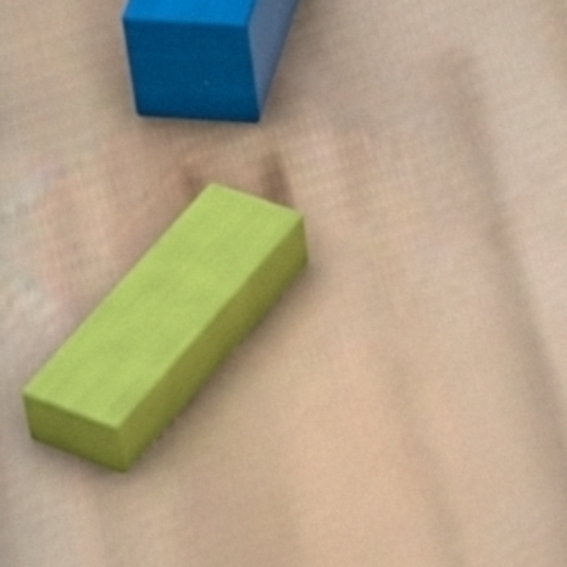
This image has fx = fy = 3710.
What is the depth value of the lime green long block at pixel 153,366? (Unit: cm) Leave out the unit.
79.2
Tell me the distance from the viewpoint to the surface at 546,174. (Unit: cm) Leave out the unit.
84.9
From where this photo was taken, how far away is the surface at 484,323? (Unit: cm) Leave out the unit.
81.4
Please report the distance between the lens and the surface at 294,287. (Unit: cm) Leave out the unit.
82.9
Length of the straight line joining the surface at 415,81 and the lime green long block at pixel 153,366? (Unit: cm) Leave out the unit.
12.3
